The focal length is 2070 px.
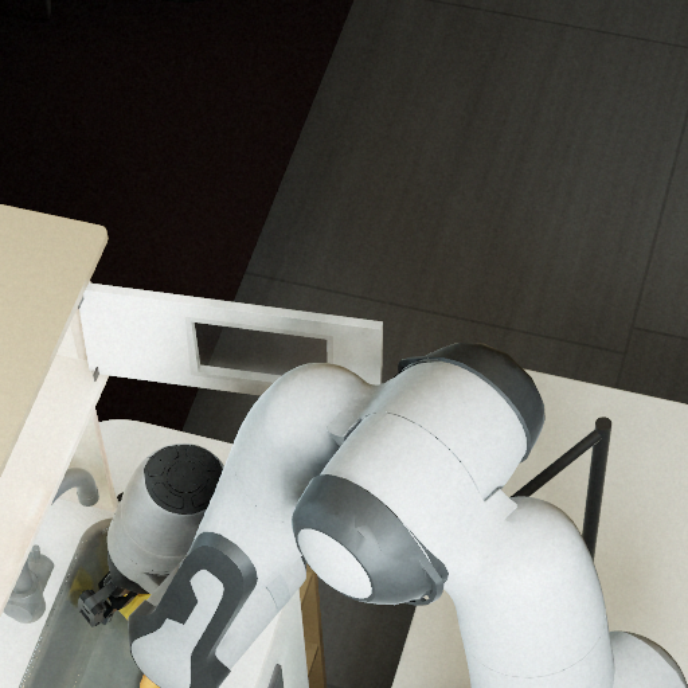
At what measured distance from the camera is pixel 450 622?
217.4cm

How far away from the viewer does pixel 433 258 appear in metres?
3.00

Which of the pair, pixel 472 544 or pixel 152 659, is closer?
pixel 472 544

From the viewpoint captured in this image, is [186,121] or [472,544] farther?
[186,121]

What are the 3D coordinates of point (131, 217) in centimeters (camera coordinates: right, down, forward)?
(-31.4, -18.7, 306.1)

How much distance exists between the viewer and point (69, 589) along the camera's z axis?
2.07 meters

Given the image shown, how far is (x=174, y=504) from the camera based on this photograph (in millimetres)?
1788

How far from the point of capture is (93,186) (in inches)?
121.99

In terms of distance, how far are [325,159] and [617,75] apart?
477 millimetres

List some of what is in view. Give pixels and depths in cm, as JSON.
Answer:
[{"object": "microwave door", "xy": [223, 352], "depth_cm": 183.8}]

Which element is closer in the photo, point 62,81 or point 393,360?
point 393,360

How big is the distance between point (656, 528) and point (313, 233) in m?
0.96

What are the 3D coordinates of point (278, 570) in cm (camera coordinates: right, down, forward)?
(-5.2, 18.1, 166.2)

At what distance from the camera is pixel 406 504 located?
144.6cm

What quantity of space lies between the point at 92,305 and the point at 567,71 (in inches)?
61.29

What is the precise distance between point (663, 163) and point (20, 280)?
4.997 feet

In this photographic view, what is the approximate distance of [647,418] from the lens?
2316 millimetres

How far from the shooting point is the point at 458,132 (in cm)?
314.6
